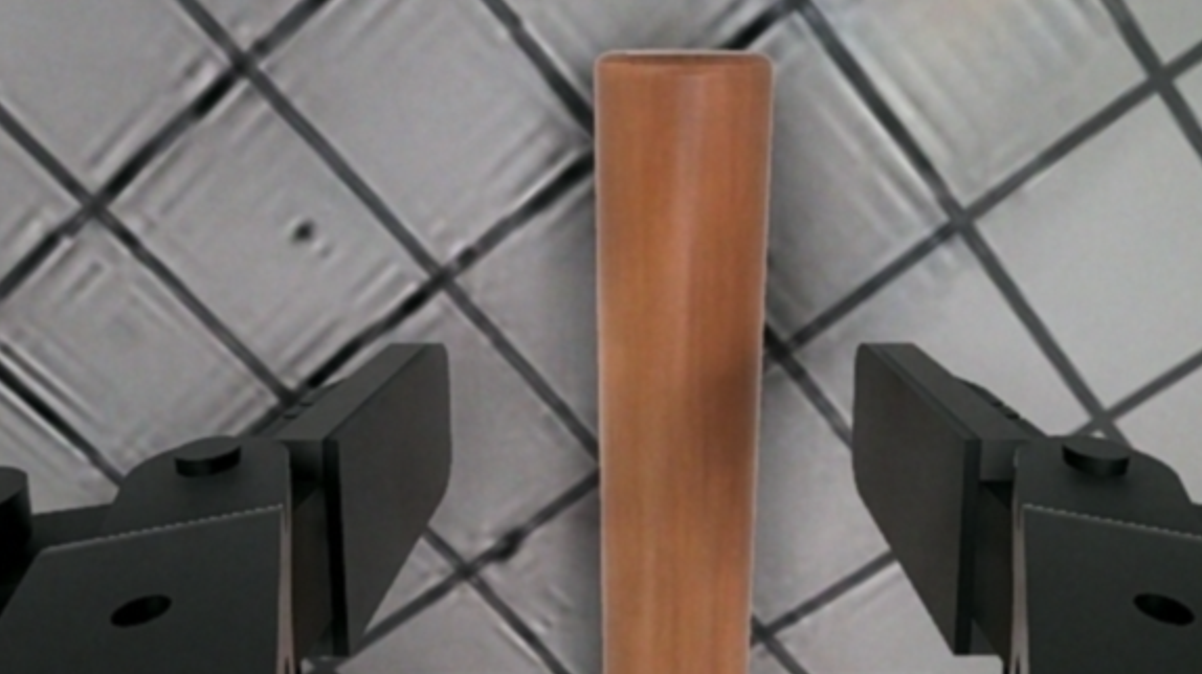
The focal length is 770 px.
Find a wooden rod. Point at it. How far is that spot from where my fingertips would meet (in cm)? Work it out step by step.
Where the fingertips would meet: at (651, 416), depth ≈ 10.8 cm
Wooden rod: at (669, 227), depth ≈ 10.5 cm
Forward = object depth - fingertip depth = 10.5 - 10.8 = -0.3 cm
Right of the fingertips ≈ 0.2 cm
Down from the fingertips ≈ -2.7 cm
Total distance = √(forward² + right² + down²) = √((-0.3)² + 0.2² + (-2.7)²) = 2.7 cm
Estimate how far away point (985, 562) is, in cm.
7.1
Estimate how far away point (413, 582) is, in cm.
15.2
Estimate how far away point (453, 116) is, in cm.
12.8
